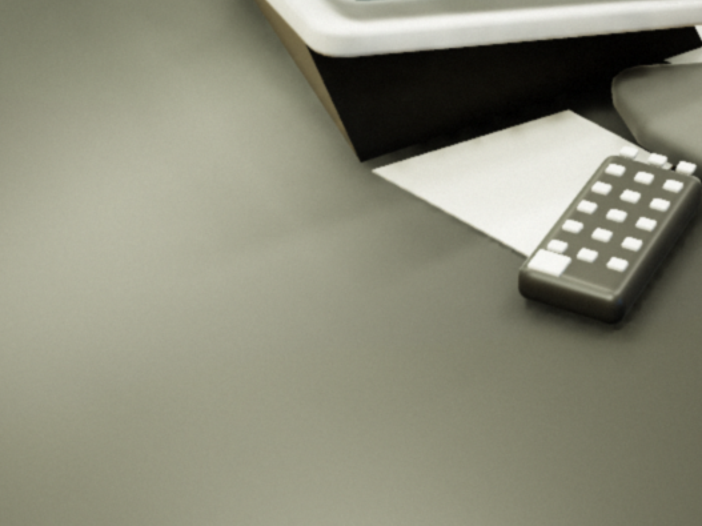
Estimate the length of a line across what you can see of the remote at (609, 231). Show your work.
Physical size ≈ 4.2 cm
Edges: (570, 205), (659, 265)
Size in pixels = √((659 − 570)² + (265 − 205)²) = 107 px
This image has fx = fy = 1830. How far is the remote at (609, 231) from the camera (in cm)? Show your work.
Distance = focal length × physical size ÷ size in pixels = 1830 × 4.2 ÷ 107 = 71.8 cm
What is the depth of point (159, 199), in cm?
74.8
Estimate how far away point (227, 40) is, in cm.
85.5
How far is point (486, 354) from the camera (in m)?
0.653
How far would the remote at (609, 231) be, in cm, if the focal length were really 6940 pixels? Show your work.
Distance = focal length × physical size ÷ size in pixels = 6940 × 4.2 ÷ 107 = 272.4 cm
